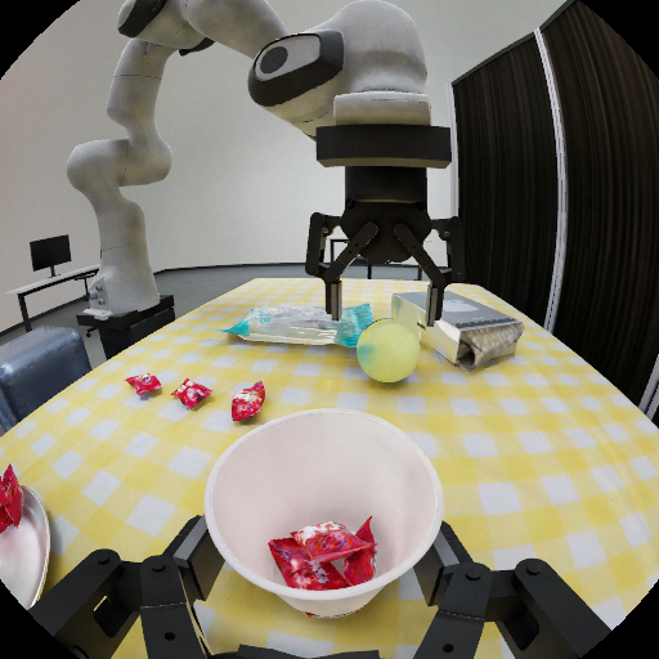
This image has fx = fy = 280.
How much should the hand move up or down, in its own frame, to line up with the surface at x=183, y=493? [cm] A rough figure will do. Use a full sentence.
In gripper coordinates, the vertical correction needed to align with the surface at x=183, y=493 is 3 centimetres down.
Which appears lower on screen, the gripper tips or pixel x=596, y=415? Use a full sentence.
In the picture, the gripper tips appear lower than pixel x=596, y=415.
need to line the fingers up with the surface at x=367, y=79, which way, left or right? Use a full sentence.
To center on the surface at x=367, y=79, the arm must translate right.
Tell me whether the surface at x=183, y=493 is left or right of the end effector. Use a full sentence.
The surface at x=183, y=493 lies to the gripper's left.
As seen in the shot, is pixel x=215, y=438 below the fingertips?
No.
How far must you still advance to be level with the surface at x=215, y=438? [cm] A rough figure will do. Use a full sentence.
The forward offset of the surface at x=215, y=438 from the gripper's fingertips along the gripper's pointing direction is 11 centimetres.
